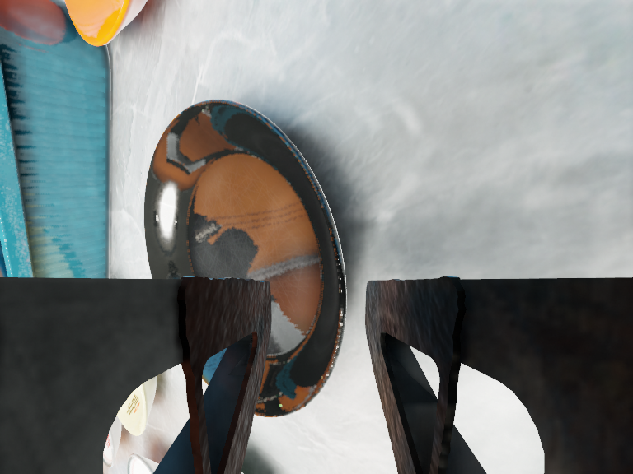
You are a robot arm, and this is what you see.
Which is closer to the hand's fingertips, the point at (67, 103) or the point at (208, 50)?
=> the point at (208, 50)
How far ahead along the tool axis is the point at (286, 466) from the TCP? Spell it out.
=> forty-seven millimetres
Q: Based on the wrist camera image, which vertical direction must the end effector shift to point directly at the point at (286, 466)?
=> down
